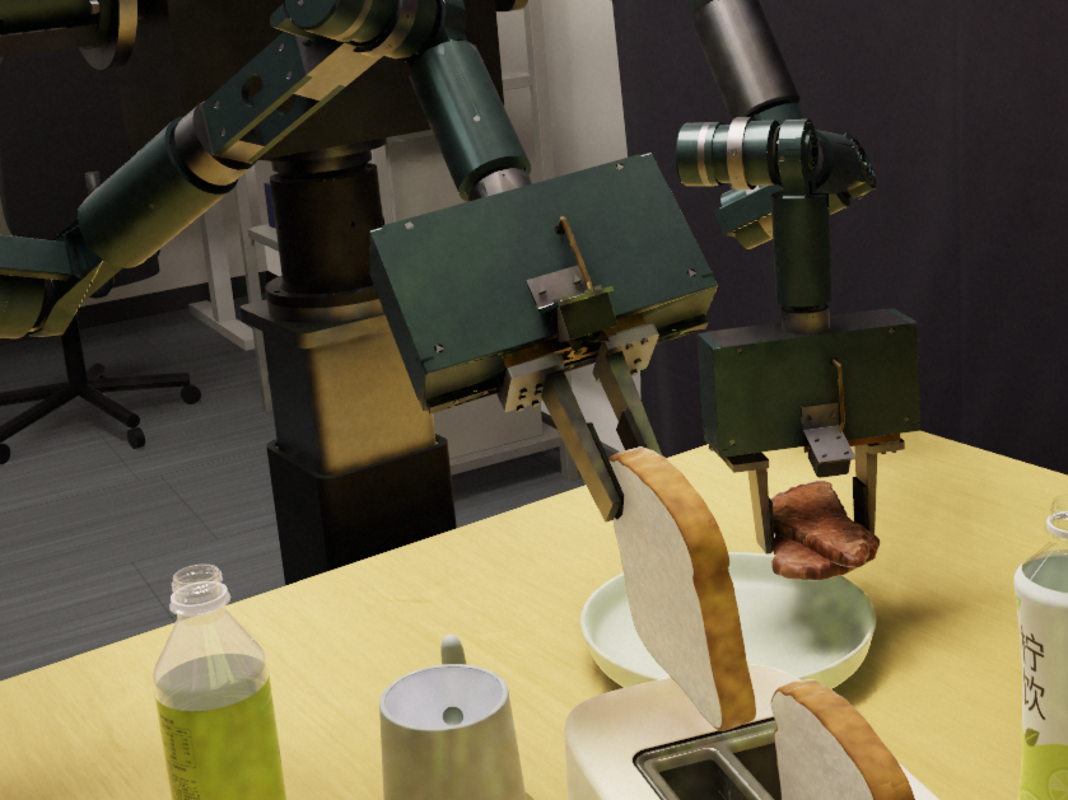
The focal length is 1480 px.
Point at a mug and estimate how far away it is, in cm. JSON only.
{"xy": [458, 775], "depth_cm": 85.7}
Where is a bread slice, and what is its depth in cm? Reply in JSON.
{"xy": [663, 564], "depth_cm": 64.6}
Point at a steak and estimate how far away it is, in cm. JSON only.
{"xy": [807, 504], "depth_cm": 112.5}
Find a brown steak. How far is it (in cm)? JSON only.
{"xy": [816, 569], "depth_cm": 105.0}
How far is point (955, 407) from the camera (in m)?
2.009
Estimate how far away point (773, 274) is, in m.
2.333
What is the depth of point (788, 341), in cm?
105.3
